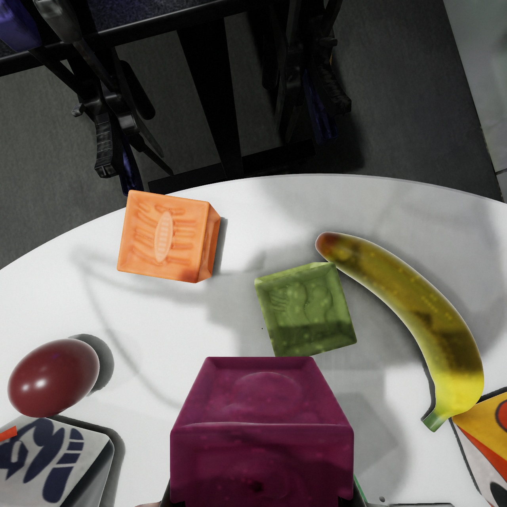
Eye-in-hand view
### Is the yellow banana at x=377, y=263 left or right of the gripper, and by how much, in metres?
0.087 meters right

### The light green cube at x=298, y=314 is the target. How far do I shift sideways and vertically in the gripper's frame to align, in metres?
0.026 meters right, 0.041 meters up

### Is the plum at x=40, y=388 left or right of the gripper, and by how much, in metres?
0.142 meters left

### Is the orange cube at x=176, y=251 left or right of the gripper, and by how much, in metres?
0.053 meters left

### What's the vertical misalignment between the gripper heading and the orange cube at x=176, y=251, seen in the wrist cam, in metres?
0.081 meters up

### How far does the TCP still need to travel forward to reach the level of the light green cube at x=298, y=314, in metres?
about 0.056 meters

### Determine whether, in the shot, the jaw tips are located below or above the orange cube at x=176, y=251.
below

